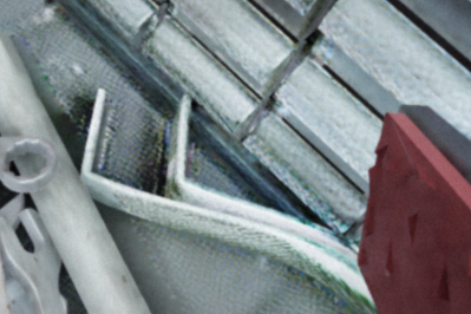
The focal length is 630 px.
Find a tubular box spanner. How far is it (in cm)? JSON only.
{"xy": [99, 265], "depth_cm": 22.9}
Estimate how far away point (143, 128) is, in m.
0.278
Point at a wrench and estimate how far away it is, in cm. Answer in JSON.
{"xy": [33, 267], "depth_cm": 22.7}
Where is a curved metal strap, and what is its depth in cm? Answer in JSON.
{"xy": [296, 239], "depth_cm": 24.0}
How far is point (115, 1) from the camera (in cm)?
24.8
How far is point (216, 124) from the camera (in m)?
0.273
